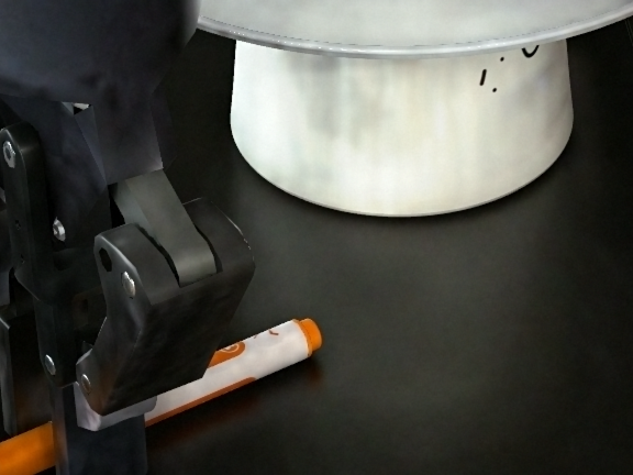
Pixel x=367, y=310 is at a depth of 33 inches.
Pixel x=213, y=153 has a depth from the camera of 35 inches.
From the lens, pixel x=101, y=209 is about 28 inches away.
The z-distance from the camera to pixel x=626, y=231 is 34 inches.
